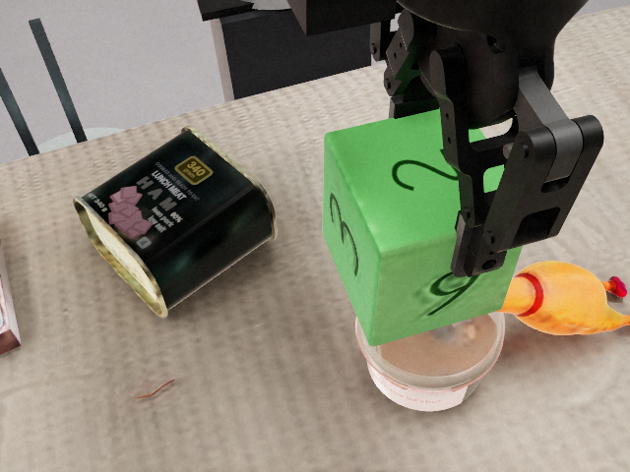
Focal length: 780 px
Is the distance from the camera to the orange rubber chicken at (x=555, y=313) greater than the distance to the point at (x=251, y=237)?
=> no
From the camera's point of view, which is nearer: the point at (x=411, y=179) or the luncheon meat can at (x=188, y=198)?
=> the point at (x=411, y=179)
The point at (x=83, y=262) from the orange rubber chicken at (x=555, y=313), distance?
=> 309 mm
